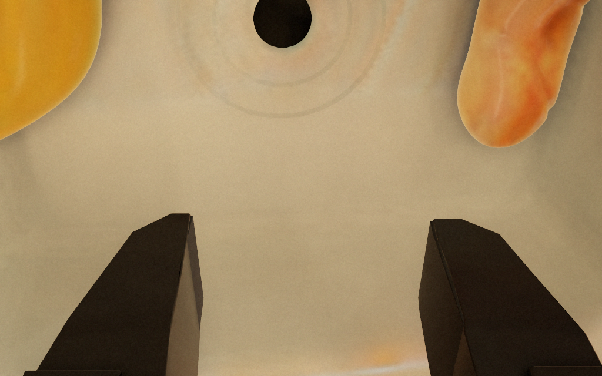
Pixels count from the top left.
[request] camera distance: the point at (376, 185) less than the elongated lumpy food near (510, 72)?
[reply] No.
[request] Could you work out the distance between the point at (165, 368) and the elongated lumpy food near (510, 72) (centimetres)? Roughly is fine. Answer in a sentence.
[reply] The vector from the point at (165, 368) to the elongated lumpy food near (510, 72) has a length of 13 centimetres.
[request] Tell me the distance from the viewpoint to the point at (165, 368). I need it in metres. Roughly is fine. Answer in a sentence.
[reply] Measured from the camera, the point at (165, 368) is 0.08 metres away.
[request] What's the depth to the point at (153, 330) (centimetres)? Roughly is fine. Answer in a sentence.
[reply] The point at (153, 330) appears at a camera distance of 8 centimetres.
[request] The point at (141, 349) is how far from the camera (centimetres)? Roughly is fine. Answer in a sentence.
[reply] The point at (141, 349) sits 8 centimetres from the camera.
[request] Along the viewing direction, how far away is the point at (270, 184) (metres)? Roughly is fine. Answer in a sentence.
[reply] Along the camera's viewing axis, the point at (270, 184) is 0.20 metres out.
